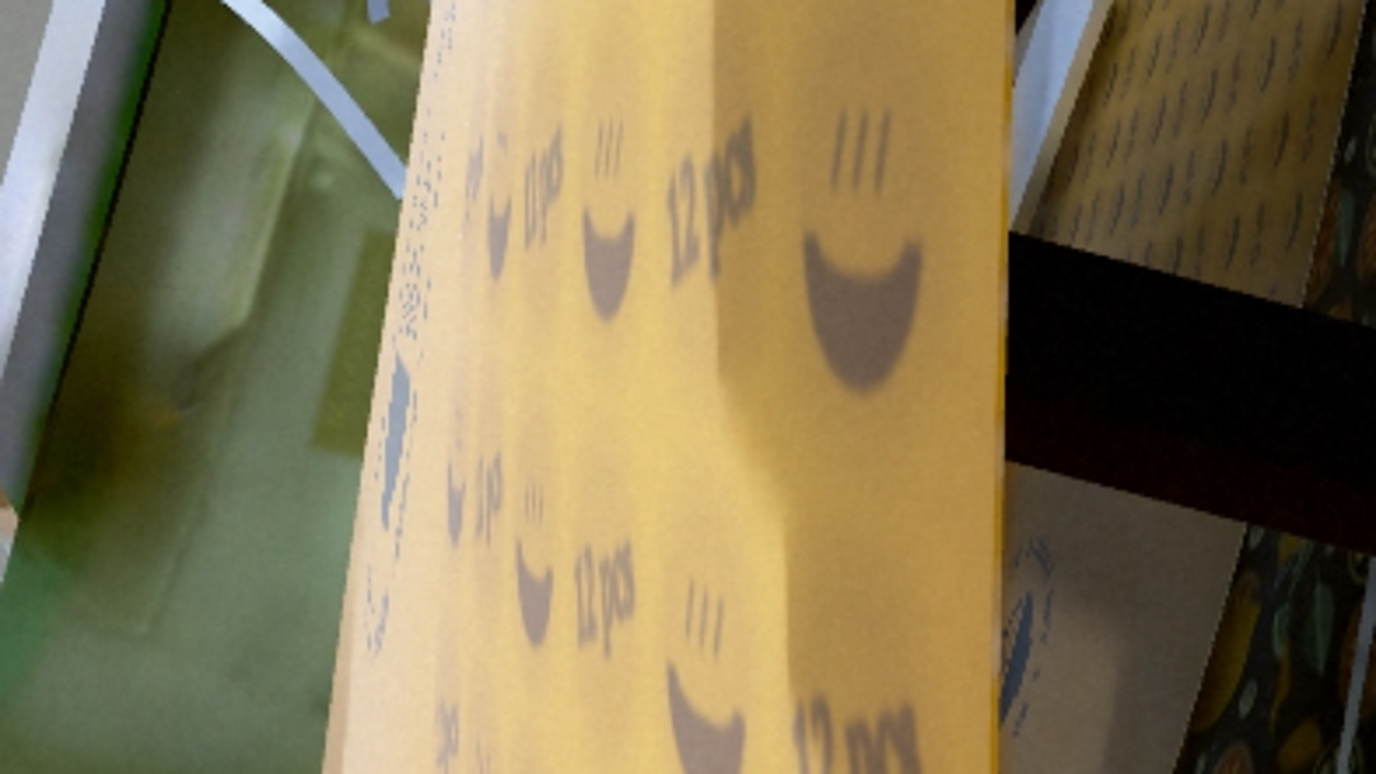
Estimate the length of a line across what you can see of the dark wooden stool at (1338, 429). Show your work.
Physical size ≈ 4.5 cm
Edge pixels: (1309, 539), (1366, 326)
Size in the image = √((1366 − 1309)² + (539 − 326)²) = 220 px
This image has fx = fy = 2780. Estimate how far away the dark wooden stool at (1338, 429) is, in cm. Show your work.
Depth = focal length × physical size ÷ size in the image = 2780 × 4.5 ÷ 220 = 56.9 cm
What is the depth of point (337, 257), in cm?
141.1
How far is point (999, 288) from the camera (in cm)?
12.6
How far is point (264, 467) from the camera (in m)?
1.380
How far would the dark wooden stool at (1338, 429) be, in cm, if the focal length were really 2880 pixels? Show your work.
Depth = focal length × physical size ÷ size in the image = 2880 × 4.5 ÷ 220 = 58.9 cm
